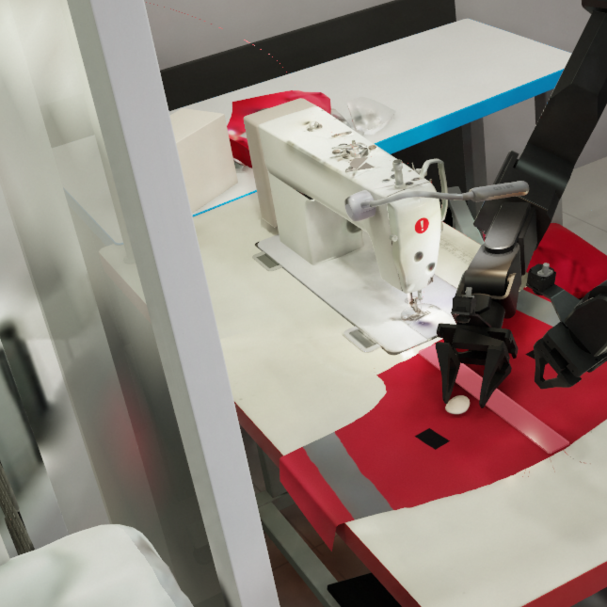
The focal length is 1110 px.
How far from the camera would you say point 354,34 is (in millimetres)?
3237

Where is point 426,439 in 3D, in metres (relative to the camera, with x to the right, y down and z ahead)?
(0.162, 0.179, 1.454)

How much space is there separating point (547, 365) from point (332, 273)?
0.455 metres

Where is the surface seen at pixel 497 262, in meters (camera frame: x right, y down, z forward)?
(0.270, -0.058, 1.546)

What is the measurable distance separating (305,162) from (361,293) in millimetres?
228

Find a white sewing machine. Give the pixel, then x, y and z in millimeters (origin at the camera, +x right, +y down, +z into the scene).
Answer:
(286, 167), at (-28, -226, 1858)

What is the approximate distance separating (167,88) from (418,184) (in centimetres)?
158.4

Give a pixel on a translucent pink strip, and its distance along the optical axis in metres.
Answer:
(523, 422), 1.451 metres

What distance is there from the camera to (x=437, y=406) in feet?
4.970

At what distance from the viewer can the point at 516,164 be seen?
70.01 inches

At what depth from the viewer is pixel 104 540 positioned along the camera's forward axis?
1264 millimetres

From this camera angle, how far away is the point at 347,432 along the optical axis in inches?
58.81

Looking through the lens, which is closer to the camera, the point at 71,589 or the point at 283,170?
the point at 71,589

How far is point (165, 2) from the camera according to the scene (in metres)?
2.963

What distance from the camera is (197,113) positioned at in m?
2.202

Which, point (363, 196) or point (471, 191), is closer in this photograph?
point (471, 191)

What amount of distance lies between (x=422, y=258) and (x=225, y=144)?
2.289 feet

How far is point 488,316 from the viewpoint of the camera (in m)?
1.501

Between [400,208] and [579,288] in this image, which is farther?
[579,288]

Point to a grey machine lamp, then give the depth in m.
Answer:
(362, 206), 1.601 m
